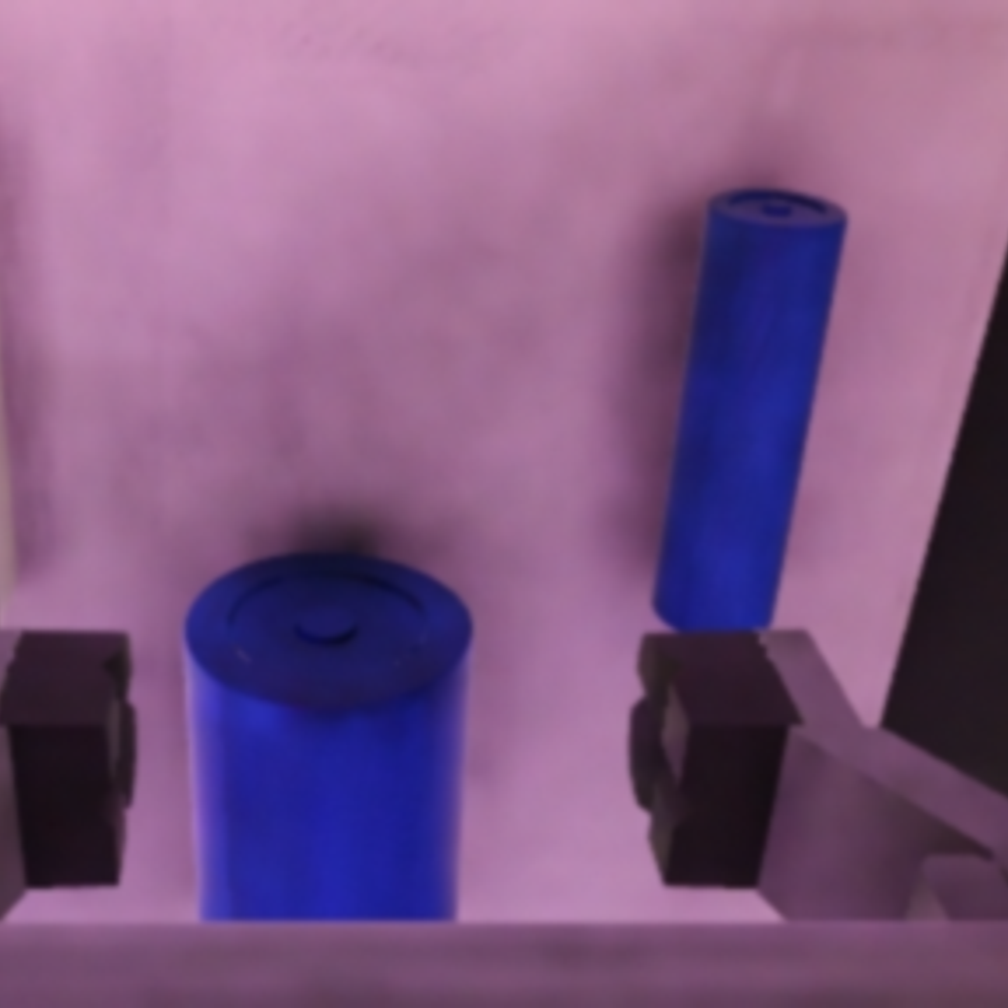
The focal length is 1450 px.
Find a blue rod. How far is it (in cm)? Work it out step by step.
Location: (733, 334)
Endpoints: (679, 402), (811, 420)
Span in pixels = sqrt((811 - 679)^2 + (420 - 402)^2) = 133 px
Physical span: about 1.4 cm
Depth = focal length * physical span / span in pixels = 1450 * 1.4 / 133 = 15.3 cm
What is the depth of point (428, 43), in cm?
14.6
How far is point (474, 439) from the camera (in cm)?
16.8
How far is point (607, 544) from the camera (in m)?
0.17
